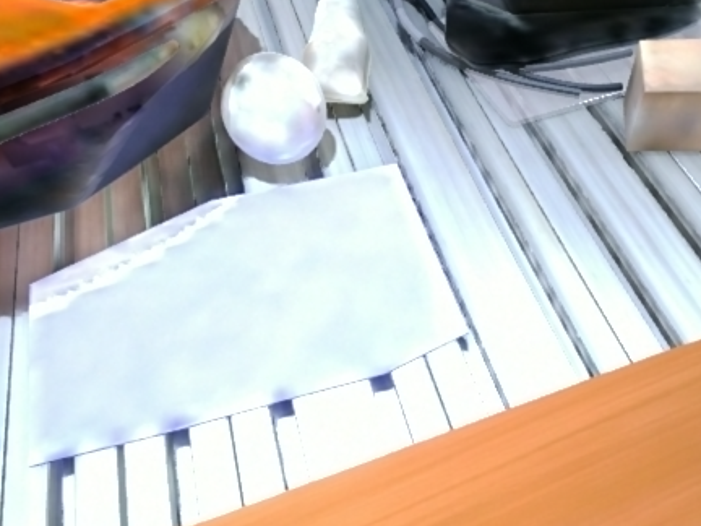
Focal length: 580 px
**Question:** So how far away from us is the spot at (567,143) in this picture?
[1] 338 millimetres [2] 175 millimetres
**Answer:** 1

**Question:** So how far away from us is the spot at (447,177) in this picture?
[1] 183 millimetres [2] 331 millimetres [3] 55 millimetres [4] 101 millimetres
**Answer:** 2

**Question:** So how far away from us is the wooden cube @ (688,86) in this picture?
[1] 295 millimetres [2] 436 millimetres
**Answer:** 1

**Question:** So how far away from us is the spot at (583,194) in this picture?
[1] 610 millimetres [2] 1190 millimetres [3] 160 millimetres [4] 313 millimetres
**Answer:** 4

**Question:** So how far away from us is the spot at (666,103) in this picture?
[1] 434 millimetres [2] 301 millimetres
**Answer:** 2

